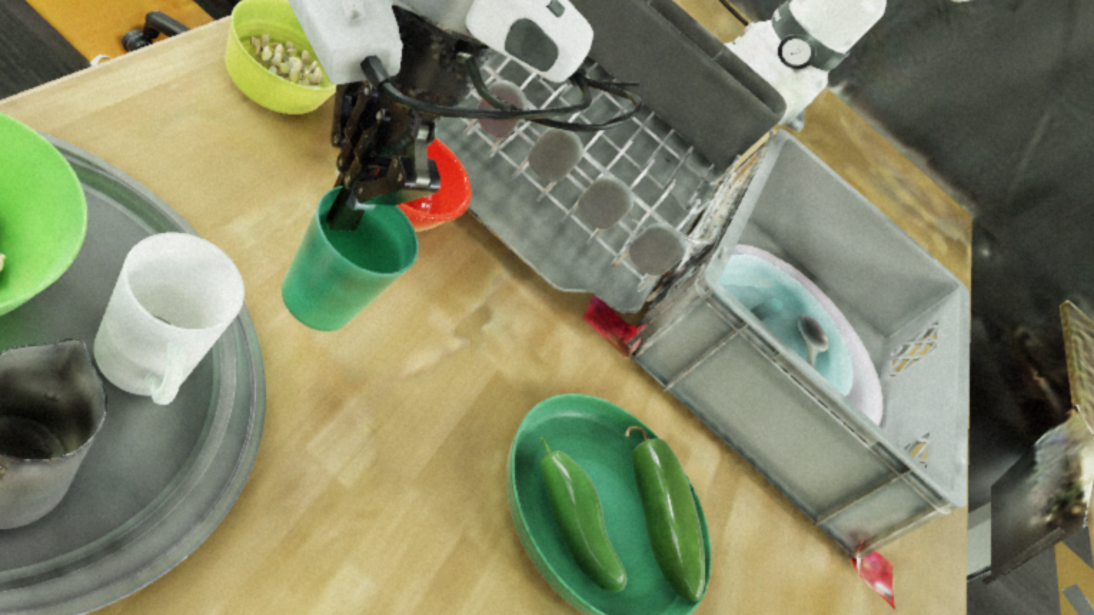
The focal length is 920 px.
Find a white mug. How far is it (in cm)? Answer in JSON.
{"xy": [173, 318], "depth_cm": 62.3}
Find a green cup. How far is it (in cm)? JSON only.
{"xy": [379, 251], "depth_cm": 65.7}
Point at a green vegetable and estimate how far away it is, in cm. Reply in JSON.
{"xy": [677, 509], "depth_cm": 71.7}
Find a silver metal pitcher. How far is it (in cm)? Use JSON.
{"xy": [3, 409], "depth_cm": 51.9}
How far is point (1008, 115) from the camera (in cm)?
160.9
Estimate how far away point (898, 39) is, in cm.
164.3
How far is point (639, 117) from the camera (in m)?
1.115
